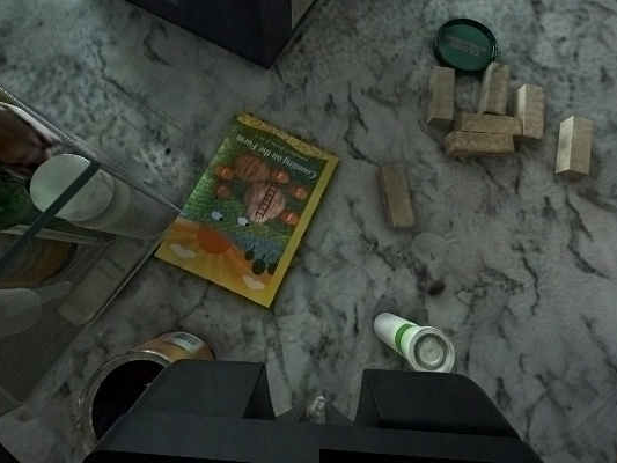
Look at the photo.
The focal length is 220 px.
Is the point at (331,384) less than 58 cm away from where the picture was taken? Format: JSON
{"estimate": true}
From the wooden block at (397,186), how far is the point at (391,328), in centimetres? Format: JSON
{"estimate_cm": 15.3}
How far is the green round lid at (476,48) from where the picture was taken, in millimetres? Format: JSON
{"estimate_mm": 314}
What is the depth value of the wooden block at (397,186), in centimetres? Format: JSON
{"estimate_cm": 26.2}
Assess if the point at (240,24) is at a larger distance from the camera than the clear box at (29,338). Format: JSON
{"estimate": true}
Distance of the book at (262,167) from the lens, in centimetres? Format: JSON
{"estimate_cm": 26.0}
